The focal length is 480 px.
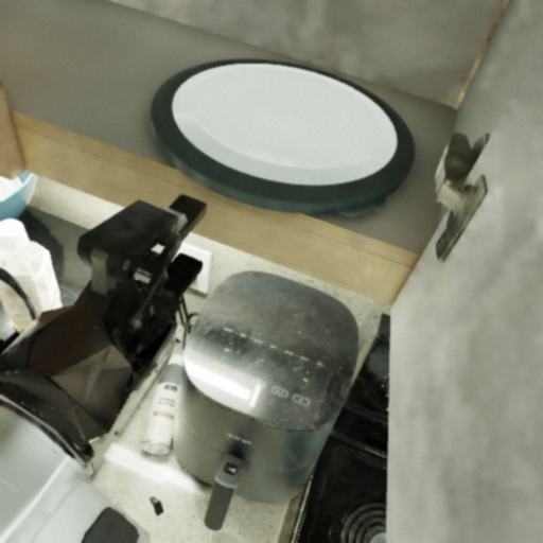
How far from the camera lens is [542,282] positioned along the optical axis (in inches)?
7.88

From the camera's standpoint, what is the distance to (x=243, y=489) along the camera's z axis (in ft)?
2.680

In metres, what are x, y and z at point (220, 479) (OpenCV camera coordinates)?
(-0.077, 0.314, 0.719)

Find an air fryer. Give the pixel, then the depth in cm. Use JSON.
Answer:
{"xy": [264, 487], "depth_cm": 79.2}

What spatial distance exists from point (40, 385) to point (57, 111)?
0.305 m

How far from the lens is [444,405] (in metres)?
0.263

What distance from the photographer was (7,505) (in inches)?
7.64

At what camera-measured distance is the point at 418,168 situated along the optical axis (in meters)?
0.468

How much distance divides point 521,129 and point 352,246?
0.544 feet

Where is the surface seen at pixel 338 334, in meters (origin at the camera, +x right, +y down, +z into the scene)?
(0.107, 0.101, 0.762)

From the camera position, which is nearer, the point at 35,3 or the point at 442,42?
the point at 442,42

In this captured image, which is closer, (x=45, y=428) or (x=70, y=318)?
(x=45, y=428)

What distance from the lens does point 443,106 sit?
0.568 metres

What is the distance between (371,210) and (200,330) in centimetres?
40.4

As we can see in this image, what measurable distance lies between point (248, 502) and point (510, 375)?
0.761 metres

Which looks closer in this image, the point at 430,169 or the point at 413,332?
the point at 413,332

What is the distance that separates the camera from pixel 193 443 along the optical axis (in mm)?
776

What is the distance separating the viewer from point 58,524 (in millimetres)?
211
